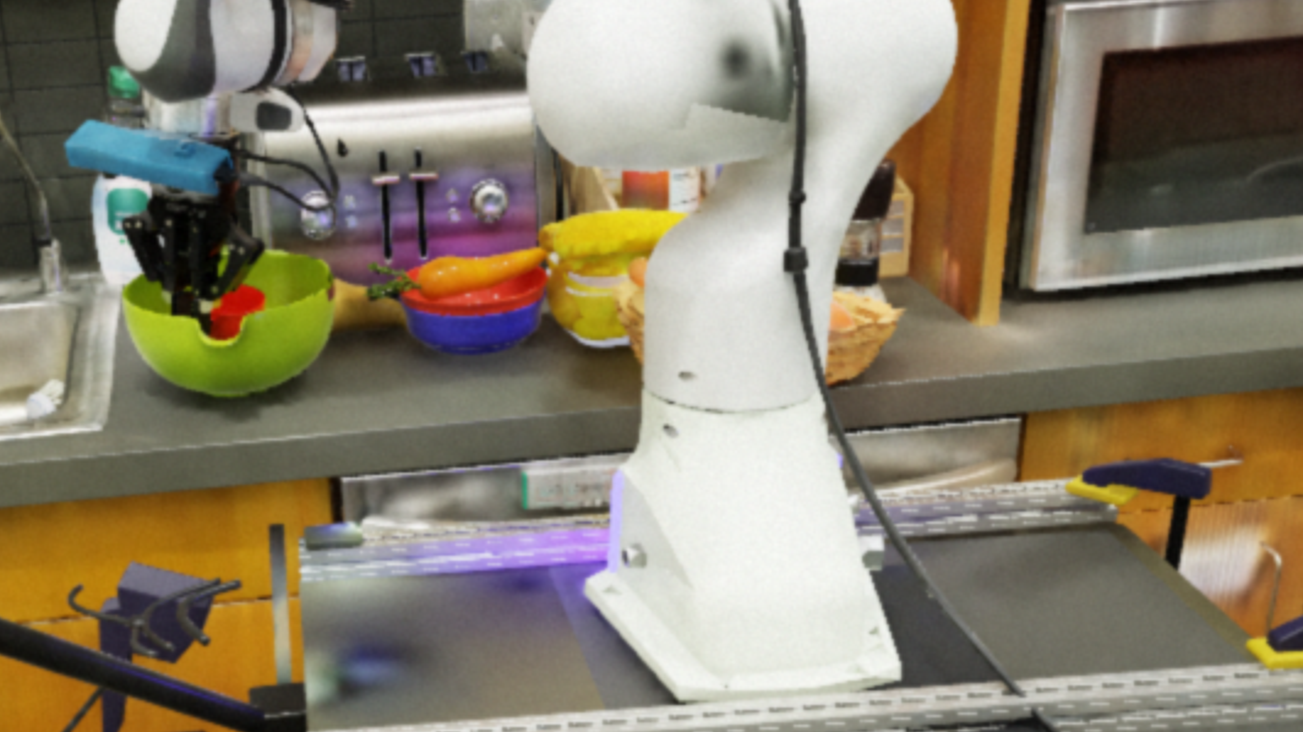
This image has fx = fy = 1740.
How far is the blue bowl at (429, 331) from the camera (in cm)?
159.6
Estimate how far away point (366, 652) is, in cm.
109.0
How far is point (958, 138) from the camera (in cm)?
159.0
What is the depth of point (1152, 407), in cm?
154.1
